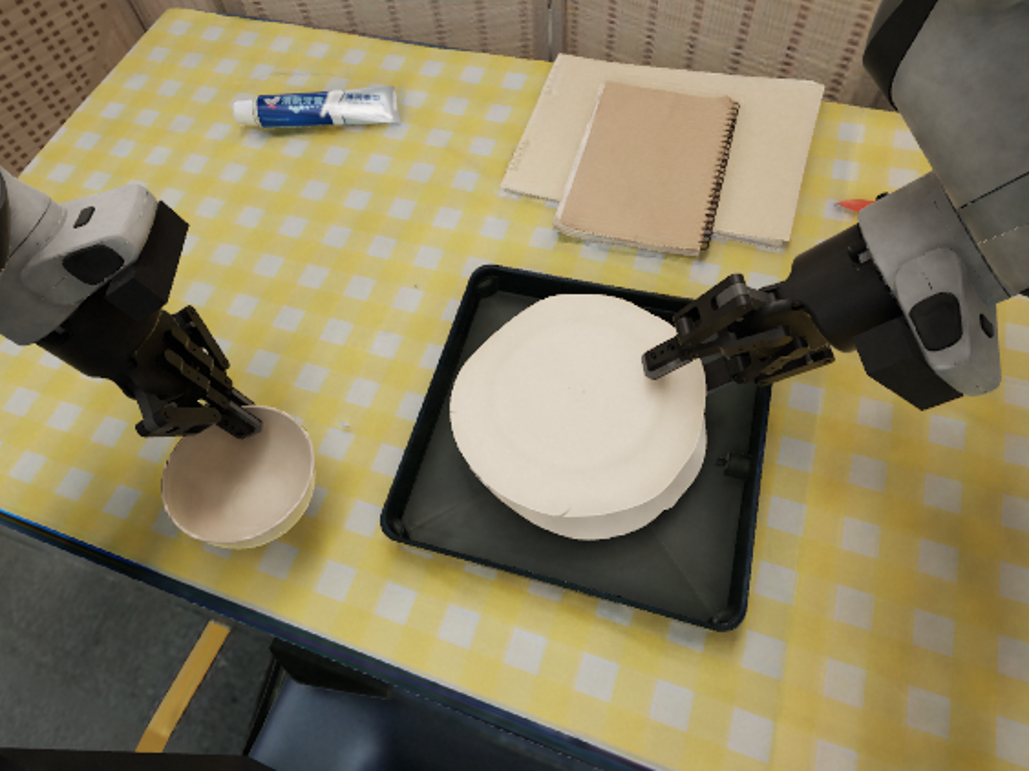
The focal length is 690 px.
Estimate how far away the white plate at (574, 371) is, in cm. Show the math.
Physical span ≈ 20.1 cm
Edges: (497, 492), (667, 323)
Span in pixels = √((667 - 497)² + (492 - 323)²) = 240 px
Distance from the camera = focal length × physical span / span in pixels = 690 × 20.1 / 240 = 57.8 cm
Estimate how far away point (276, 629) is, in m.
0.553
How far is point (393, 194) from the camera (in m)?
0.774
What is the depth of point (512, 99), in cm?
82.7
